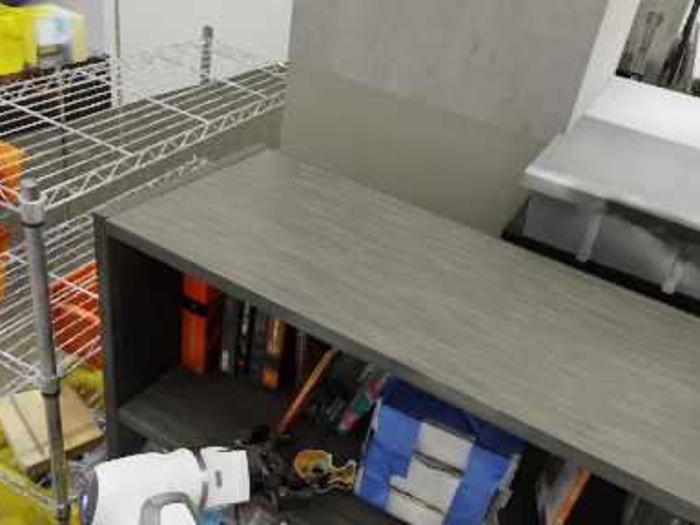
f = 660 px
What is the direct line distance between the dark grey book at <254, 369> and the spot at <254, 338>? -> approx. 6.7cm
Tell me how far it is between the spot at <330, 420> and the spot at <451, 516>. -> approx. 25.7cm
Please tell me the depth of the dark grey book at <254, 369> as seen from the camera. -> approx. 117.6cm
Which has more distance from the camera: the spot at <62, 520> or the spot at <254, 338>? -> the spot at <62, 520>
